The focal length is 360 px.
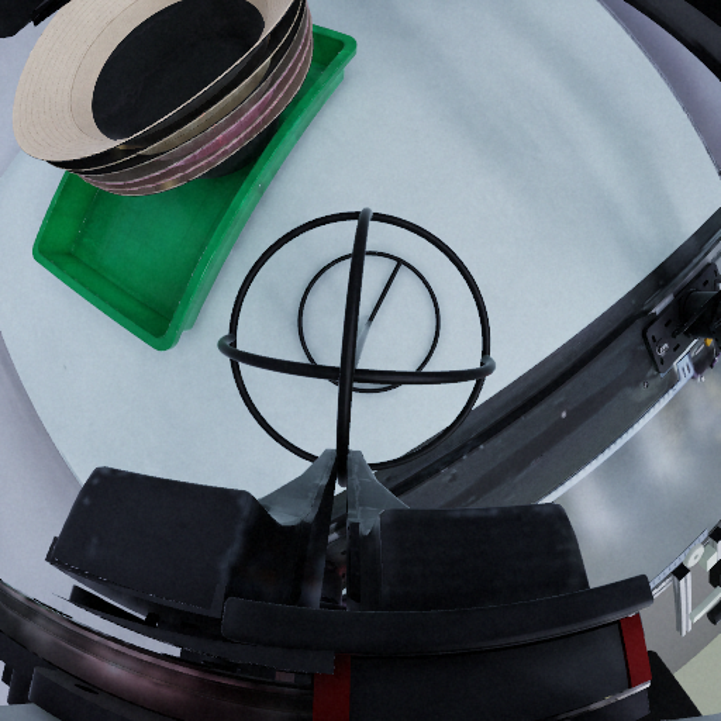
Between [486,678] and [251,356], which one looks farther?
[251,356]

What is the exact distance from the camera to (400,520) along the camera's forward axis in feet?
0.10

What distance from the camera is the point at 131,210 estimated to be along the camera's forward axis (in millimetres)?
350

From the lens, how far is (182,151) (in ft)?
0.77

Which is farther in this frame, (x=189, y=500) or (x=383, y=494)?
(x=383, y=494)

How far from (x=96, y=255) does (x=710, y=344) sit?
86.0 centimetres

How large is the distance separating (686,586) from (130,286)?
1061 millimetres

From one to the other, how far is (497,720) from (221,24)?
0.43m

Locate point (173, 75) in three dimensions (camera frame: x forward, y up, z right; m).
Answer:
(0.251, 0.285, -0.186)

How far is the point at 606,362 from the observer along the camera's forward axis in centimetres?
37.0

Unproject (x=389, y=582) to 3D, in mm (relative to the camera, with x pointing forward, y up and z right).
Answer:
(27, -19, 2)

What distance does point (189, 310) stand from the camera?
0.31 metres

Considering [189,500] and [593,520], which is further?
[593,520]

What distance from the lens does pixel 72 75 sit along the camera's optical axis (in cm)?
17.4

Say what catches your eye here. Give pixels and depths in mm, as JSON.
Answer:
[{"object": "black wire hat stand", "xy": [354, 375], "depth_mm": 123}]

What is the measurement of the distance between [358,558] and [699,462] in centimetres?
66.0

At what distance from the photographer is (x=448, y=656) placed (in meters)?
0.02

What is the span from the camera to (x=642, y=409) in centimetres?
37.9
